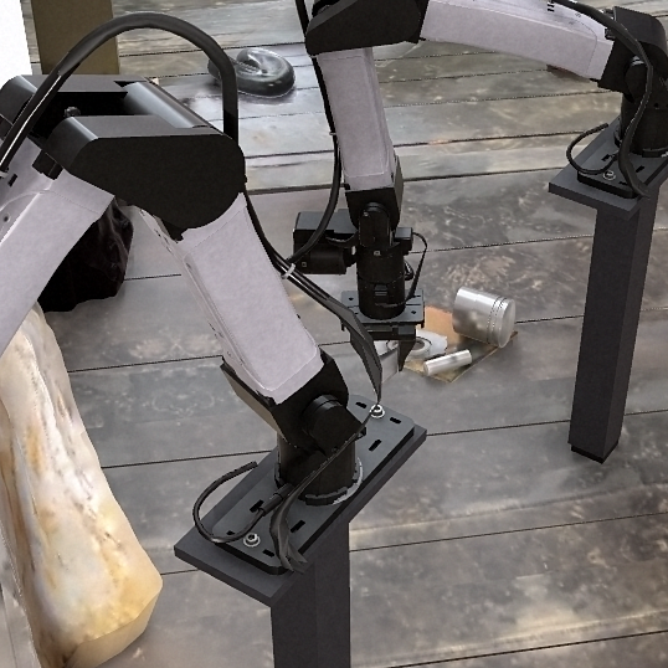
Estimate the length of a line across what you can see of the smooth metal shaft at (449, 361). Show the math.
Physical size ≈ 6.8 cm
Edges: (423, 369), (470, 355)
Apparent size = √((470 - 423)² + (369 - 355)²) = 49 px
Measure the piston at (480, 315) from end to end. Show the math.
Physical size ≈ 8.9 cm
Edges: (453, 307), (513, 326)
Apparent size = √((513 - 453)² + (326 - 307)²) = 63 px
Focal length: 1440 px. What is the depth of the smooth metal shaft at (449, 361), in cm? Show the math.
Depth = focal length × physical size / apparent size = 1440 × 6.8 / 49 = 199.8 cm
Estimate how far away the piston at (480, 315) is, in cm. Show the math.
Depth = focal length × physical size / apparent size = 1440 × 8.9 / 63 = 203.4 cm
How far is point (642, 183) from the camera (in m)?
1.502
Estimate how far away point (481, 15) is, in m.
1.469
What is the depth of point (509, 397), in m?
1.944
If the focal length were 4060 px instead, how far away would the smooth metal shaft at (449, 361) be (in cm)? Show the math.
Depth = focal length × physical size / apparent size = 4060 × 6.8 / 49 = 563.4 cm
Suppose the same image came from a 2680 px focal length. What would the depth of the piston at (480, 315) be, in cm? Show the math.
Depth = focal length × physical size / apparent size = 2680 × 8.9 / 63 = 378.6 cm
